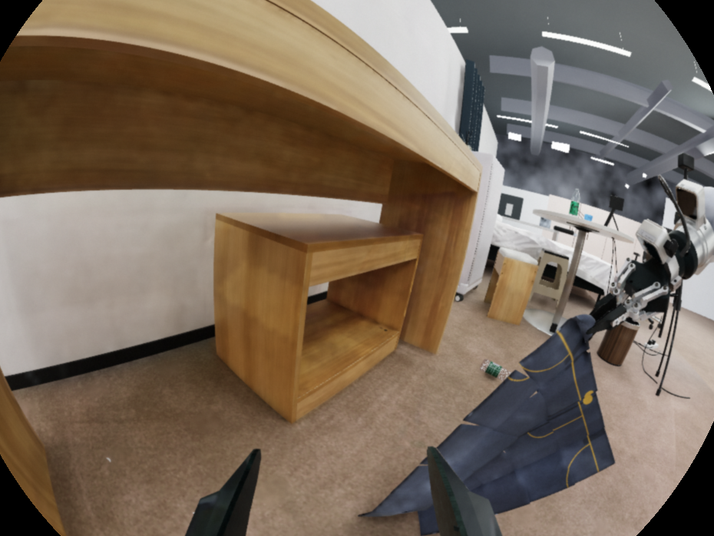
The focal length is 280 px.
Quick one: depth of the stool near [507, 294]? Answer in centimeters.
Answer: Estimated at 151.2 cm.
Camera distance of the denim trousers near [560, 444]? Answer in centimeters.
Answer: Roughly 28.4 cm.
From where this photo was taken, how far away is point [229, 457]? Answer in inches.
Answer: Point [229, 457] sits about 19.0 in away.
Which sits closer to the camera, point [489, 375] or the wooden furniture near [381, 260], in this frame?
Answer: Closer: the wooden furniture near [381, 260]
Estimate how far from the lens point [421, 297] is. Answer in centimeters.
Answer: 111.3 cm.
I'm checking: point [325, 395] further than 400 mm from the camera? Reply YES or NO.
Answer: YES
